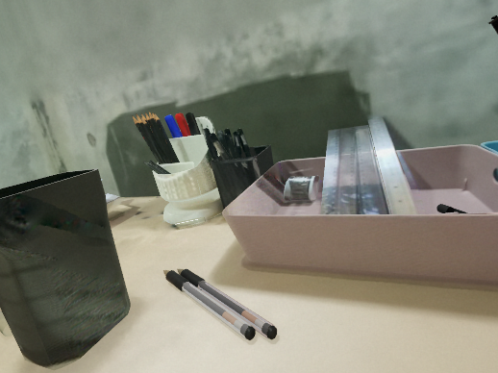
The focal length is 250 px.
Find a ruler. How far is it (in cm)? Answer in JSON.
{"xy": [370, 202], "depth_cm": 30.1}
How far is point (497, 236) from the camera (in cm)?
18.2
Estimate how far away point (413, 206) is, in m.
0.28
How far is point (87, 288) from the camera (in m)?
0.20
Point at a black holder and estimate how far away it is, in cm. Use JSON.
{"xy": [66, 265], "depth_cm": 19.2}
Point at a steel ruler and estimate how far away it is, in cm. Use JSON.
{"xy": [387, 155], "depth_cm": 38.1}
